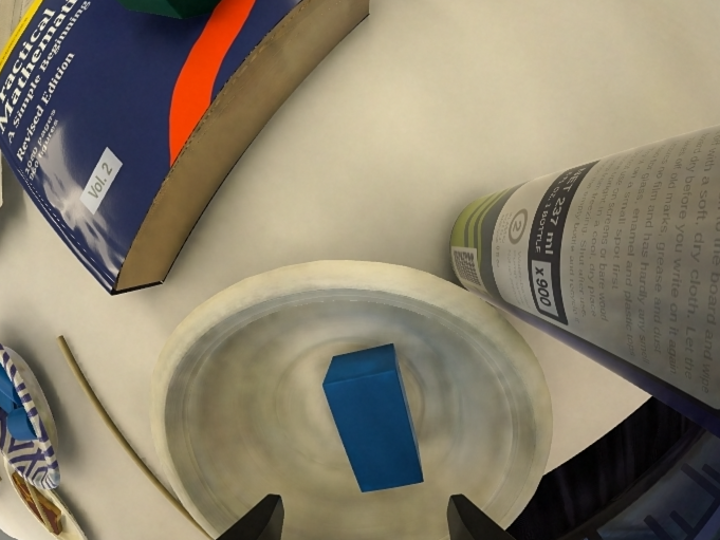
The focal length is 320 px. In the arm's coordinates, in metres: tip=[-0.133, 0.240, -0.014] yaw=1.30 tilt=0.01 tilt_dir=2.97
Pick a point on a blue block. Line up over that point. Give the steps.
Blue block: at (381, 408)
Going straight down, the gripper lands at: (365, 449)
Error right in the image ≈ 0.006 m
Error up in the image ≈ 0.021 m
Image right, in the arm's axes = (cos(yaw), sin(yaw)) = (cos(1.30), sin(1.30)) = (0.267, 0.964)
Image up, in the arm's axes = (-sin(yaw), cos(yaw)) = (-0.964, 0.267)
Move = error right · image right + error up · image up = 0.006 · (0.267, 0.964) + 0.021 · (-0.964, 0.267) = (-0.019, 0.011) m
Goal = tip + move = (-0.133, 0.240) + (-0.019, 0.011) = (-0.152, 0.251) m
Distance to move = √((-0.019)² + 0.011²) = 0.022 m
Lined up already (within 0.02 m)? 0.022 ≥ 0.02, so no
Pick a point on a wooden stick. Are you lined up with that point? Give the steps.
Wooden stick: at (75, 371)
Going straight down, the gripper lands at: (365, 449)
Error right in the image ≈ -0.198 m
Error up in the image ≈ 0.005 m
Image right, in the arm's axes = (cos(yaw), sin(yaw)) = (cos(1.30), sin(1.30)) = (0.267, 0.964)
Image up, in the arm's axes = (-sin(yaw), cos(yaw)) = (-0.964, 0.267)
Move = error right · image right + error up · image up = -0.198 · (0.267, 0.964) + 0.005 · (-0.964, 0.267) = (-0.058, -0.190) m
Goal = tip + move = (-0.133, 0.240) + (-0.058, -0.190) = (-0.191, 0.050) m
Distance to move = √((-0.058)² + (-0.190)²) = 0.199 m
Lined up (within 0.02 m)? 0.199 ≥ 0.02, so no
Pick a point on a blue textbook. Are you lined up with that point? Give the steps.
Blue textbook: at (84, 117)
Going straight down, the gripper lands at: (365, 449)
Error right in the image ≈ -0.128 m
Error up in the image ≈ 0.147 m
Image right, in the arm's axes = (cos(yaw), sin(yaw)) = (cos(1.30), sin(1.30)) = (0.267, 0.964)
Image up, in the arm's axes = (-sin(yaw), cos(yaw)) = (-0.964, 0.267)
Move = error right · image right + error up · image up = -0.128 · (0.267, 0.964) + 0.147 · (-0.964, 0.267) = (-0.176, -0.084) m
Goal = tip + move = (-0.133, 0.240) + (-0.176, -0.084) = (-0.309, 0.156) m
Distance to move = √((-0.176)² + (-0.084)²) = 0.195 m
Lined up (within 0.02 m)? 0.195 ≥ 0.02, so no
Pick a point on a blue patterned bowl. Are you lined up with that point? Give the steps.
Blue patterned bowl: at (44, 461)
Going straight down, the gripper lands at: (365, 449)
Error right in the image ≈ -0.288 m
Error up in the image ≈ -0.094 m
Image right, in the arm's axes = (cos(yaw), sin(yaw)) = (cos(1.30), sin(1.30)) = (0.267, 0.964)
Image up, in the arm's axes = (-sin(yaw), cos(yaw)) = (-0.964, 0.267)
Move = error right · image right + error up · image up = -0.288 · (0.267, 0.964) + (-0.094) · (-0.964, 0.267) = (0.014, -0.303) m
Goal = tip + move = (-0.133, 0.240) + (0.014, -0.303) = (-0.119, -0.063) m
Distance to move = √(0.014² + (-0.303)²) = 0.303 m
Lined up (within 0.02 m)? 0.303 ≥ 0.02, so no
